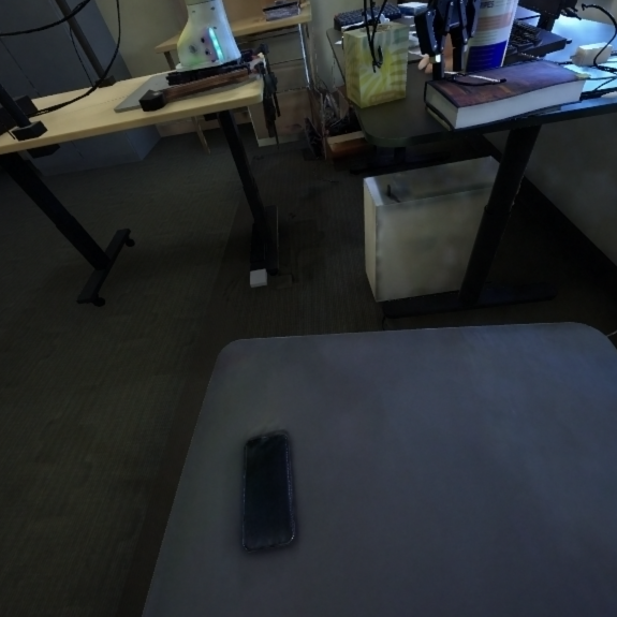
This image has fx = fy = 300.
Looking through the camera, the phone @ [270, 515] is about 456mm away.
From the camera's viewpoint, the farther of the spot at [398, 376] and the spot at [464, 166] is the spot at [464, 166].
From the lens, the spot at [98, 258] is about 1580mm away.
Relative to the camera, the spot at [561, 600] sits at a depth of 347mm.
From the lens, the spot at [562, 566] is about 366mm away.
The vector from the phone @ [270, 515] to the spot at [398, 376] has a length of 319mm.
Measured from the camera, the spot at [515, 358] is 558mm away.
